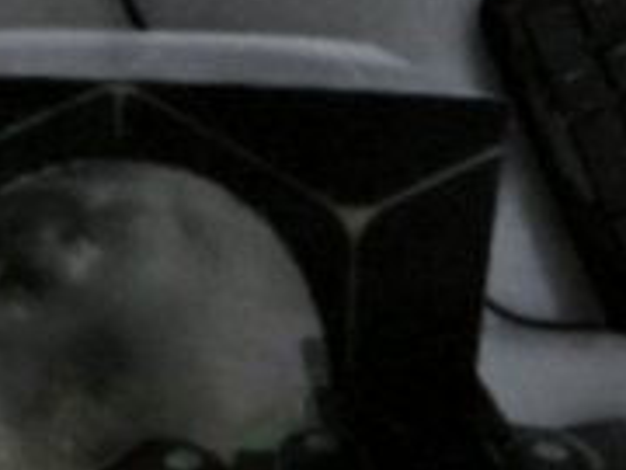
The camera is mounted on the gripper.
point-to-point distance point column 530, row 151–point column 22, row 19 (centimeters):
18.9
point column 478, row 252 distance from lens (centimeters):
14.1
direct distance point column 262, row 120–point column 558, row 388 (centimeters):
27.7
point column 255, row 200 camera depth (centimeters):
13.5
distance from camera to point column 262, row 120 (centimeters):
13.3
depth reading for point column 530, row 151 (centimeters):
34.5
camera-to-point column 439, row 245 distance (centimeters):
14.0
